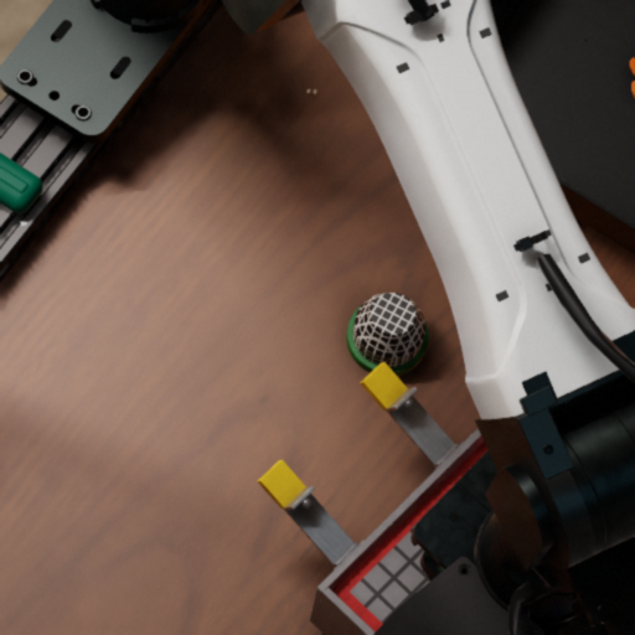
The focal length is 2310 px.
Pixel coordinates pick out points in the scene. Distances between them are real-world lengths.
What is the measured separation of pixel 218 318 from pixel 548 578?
36.7cm

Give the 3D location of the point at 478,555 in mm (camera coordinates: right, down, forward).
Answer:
(72, 106, 1035)

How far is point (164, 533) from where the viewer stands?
4.030ft

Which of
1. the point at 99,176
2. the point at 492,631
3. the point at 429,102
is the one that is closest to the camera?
the point at 429,102

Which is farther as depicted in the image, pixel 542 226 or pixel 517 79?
pixel 517 79

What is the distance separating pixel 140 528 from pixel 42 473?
0.201 ft

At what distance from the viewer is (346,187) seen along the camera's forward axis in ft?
4.303

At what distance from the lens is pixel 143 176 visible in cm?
130.6

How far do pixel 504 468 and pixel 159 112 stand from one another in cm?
49.4

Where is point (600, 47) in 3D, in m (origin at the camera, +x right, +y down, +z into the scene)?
(0.166, -0.158, 1.352)

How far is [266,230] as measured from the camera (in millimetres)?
1299

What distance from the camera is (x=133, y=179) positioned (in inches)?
51.40

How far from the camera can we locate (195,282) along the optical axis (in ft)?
4.213

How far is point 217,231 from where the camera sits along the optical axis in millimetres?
1297

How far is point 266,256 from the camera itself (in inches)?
50.89

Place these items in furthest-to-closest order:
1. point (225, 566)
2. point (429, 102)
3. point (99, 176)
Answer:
point (99, 176) > point (225, 566) > point (429, 102)

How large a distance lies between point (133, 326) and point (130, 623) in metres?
0.167

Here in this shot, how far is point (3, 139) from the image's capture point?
1.288 meters

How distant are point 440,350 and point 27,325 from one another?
0.748ft

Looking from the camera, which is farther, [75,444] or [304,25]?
[304,25]

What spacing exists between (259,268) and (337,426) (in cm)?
10.2

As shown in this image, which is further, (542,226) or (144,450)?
(144,450)

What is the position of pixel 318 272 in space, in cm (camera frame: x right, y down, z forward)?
(0.0, -2.5, 129.1)
